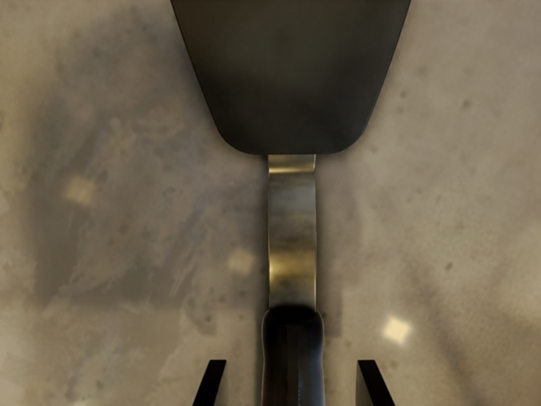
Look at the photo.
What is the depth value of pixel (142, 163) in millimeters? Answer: About 138 mm.
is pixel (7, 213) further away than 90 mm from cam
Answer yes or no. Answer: Yes.
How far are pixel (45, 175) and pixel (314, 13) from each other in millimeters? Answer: About 134 mm.
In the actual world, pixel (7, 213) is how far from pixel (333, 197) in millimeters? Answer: About 152 mm.
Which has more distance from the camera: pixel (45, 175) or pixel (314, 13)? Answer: Pixel (45, 175).
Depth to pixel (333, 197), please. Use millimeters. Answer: About 135 mm.
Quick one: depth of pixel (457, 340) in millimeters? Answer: About 141 mm.
